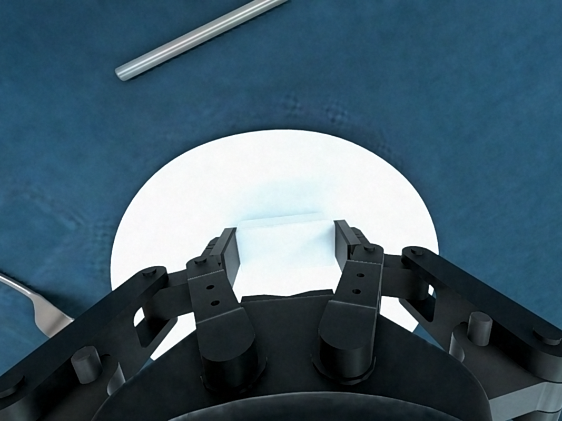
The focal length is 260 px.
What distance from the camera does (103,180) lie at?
16.1 cm

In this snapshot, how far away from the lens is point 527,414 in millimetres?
61

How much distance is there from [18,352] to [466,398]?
0.29 metres

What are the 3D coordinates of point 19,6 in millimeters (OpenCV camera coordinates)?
(-118, -94, 129)

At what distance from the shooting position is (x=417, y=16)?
131mm

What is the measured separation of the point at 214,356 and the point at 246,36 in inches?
5.57

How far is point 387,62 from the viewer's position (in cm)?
13.8

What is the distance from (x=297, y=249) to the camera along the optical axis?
15.1 cm

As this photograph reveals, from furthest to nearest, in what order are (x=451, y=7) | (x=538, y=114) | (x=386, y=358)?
(x=538, y=114), (x=451, y=7), (x=386, y=358)

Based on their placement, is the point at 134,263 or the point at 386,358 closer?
the point at 386,358

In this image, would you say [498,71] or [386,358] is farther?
[498,71]

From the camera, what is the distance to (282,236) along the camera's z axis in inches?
5.83

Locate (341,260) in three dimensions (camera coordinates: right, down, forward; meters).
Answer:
(0.032, 0.026, 0.135)

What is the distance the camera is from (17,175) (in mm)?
159

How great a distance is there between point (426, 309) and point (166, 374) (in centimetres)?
9.1

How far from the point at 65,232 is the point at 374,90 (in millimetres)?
204

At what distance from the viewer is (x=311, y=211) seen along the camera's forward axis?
0.17 meters
